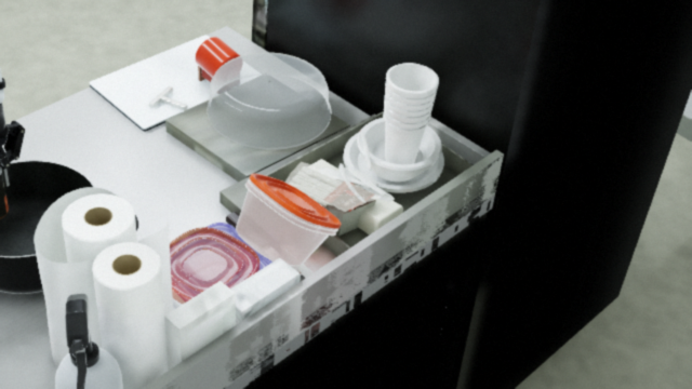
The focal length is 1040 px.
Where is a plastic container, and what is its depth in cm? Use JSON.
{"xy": [264, 213], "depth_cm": 169.1}
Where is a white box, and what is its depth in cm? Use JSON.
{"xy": [198, 321], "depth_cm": 149.6}
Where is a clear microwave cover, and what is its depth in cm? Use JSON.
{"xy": [243, 96], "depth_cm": 201.6}
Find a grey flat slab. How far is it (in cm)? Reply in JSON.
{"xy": [199, 136], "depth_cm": 202.8}
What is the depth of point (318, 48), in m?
2.221
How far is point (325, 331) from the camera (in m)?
1.787
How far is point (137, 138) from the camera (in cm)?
205.7
